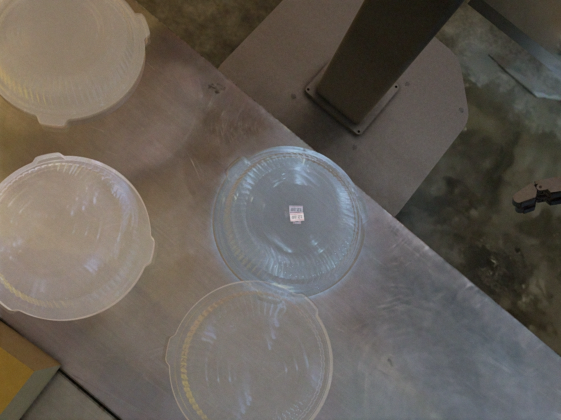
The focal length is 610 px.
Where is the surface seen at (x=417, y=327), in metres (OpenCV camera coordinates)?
(0.219, 0.189, 0.973)

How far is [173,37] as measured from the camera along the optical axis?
1.007 metres

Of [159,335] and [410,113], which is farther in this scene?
[410,113]

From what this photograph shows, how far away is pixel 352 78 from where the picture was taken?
1.336m

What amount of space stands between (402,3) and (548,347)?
62.8cm

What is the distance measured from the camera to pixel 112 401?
872mm

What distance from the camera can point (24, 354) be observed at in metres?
0.757

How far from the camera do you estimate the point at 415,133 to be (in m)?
1.525

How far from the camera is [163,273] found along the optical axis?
923 millimetres

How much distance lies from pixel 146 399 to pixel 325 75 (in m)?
0.840

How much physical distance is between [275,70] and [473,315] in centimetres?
79.1

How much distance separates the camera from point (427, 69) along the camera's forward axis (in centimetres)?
156.9

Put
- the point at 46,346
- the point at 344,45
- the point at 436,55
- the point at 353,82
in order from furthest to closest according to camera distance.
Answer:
the point at 436,55, the point at 353,82, the point at 344,45, the point at 46,346

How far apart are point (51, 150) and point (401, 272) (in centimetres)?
58.3

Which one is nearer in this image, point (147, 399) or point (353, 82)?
point (147, 399)

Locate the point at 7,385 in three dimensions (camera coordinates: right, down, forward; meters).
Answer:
(-0.312, 0.200, 0.694)

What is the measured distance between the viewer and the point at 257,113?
39.54 inches

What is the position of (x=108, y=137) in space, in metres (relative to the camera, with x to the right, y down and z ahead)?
(-0.270, -0.114, 0.953)

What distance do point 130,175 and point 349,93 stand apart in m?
0.630

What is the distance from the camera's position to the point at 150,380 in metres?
0.887

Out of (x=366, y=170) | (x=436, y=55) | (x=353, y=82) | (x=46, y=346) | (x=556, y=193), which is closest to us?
(x=556, y=193)

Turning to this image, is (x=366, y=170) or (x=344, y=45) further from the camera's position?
(x=366, y=170)

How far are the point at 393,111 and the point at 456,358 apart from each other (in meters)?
0.737
